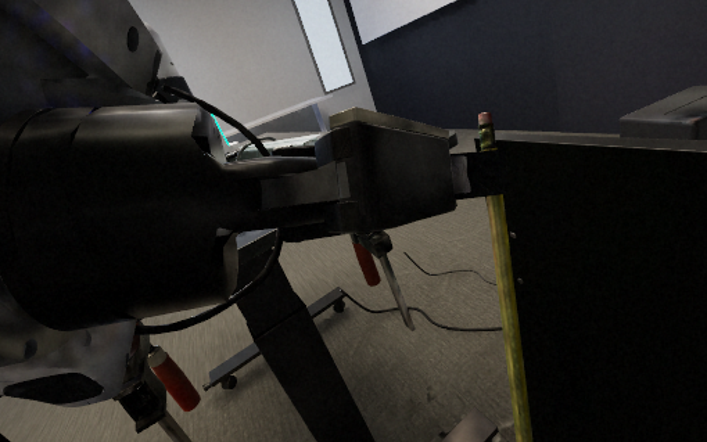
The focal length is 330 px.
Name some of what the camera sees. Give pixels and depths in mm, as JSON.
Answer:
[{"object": "yellow pencil", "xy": [510, 347], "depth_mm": 163}]

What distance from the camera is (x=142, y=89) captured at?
0.170 m

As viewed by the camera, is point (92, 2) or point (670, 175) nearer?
point (92, 2)

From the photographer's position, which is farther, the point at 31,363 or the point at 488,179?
the point at 488,179

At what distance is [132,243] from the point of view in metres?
0.090

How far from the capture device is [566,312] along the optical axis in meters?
0.399

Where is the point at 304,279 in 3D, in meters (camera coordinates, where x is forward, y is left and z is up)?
(1.846, 0.271, -0.320)

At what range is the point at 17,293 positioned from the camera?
0.086 meters

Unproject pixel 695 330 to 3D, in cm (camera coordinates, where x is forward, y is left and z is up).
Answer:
(27.4, -29.0, -9.2)

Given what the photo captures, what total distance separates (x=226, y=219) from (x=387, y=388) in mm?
1140

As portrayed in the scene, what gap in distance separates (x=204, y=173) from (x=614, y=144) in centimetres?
31.1

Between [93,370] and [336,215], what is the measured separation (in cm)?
12.3

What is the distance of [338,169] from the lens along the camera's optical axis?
0.264ft

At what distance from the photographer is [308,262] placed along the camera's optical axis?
1997 mm

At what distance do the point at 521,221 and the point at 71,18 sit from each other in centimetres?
41.6

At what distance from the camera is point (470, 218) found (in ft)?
5.975

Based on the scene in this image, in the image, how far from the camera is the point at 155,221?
90mm
